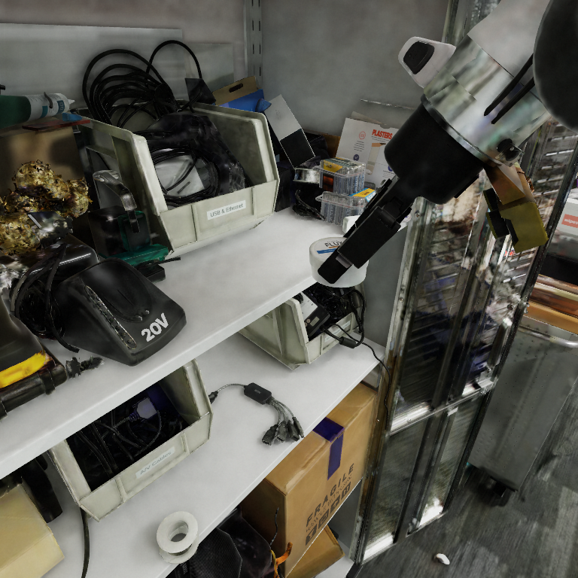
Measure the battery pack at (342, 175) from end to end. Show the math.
Real size ≈ 8.9 cm
Edges: (313, 168), (364, 182)
Size in pixels = √((364 − 313)² + (182 − 168)²) = 53 px
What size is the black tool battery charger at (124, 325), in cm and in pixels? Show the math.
Real size ≈ 10.7 cm
Edges: (68, 278), (156, 352)
Size in pixels = √((156 − 68)² + (352 − 278)²) = 115 px
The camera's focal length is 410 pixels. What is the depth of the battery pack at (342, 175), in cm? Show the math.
Distance = focal length × real size ÷ size in pixels = 410 × 8.9 ÷ 53 = 68.8 cm
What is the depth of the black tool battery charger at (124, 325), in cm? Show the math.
Distance = focal length × real size ÷ size in pixels = 410 × 10.7 ÷ 115 = 38.1 cm
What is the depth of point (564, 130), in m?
0.768
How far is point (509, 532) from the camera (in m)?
1.607
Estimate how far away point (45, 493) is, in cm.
55.0
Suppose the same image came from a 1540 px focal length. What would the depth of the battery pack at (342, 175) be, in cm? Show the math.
Distance = focal length × real size ÷ size in pixels = 1540 × 8.9 ÷ 53 = 258.6 cm
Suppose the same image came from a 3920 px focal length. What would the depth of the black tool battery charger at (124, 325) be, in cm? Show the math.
Distance = focal length × real size ÷ size in pixels = 3920 × 10.7 ÷ 115 = 364.7 cm
